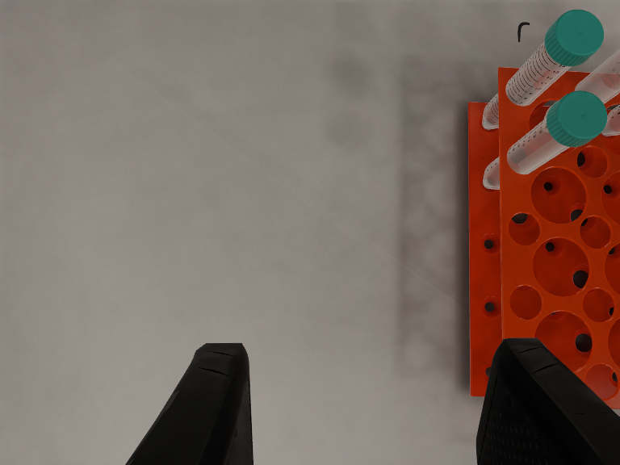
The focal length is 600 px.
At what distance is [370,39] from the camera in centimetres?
37.5

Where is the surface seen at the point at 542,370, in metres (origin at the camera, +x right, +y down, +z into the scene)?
(0.026, 0.016, 0.068)

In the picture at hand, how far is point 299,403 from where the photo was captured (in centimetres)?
33.6

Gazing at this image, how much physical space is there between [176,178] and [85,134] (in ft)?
0.197

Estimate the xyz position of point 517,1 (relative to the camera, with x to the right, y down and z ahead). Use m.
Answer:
(0.132, -0.148, 0.385)

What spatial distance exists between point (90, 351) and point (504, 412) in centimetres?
30.4

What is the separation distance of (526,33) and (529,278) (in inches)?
6.85

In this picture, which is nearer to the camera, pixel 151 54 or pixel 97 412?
pixel 97 412

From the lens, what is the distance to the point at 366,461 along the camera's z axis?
333 mm

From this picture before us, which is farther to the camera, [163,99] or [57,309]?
[163,99]

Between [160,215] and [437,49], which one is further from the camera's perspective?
[437,49]

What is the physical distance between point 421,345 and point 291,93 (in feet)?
0.553

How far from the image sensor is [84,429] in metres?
0.328

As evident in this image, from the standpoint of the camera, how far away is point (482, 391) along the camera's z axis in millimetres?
333

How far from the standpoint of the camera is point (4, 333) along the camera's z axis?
13.15 inches

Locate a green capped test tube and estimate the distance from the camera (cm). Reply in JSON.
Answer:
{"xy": [530, 73], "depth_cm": 28.3}

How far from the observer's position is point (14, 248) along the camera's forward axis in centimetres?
34.2

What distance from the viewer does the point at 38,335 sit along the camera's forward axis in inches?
13.18
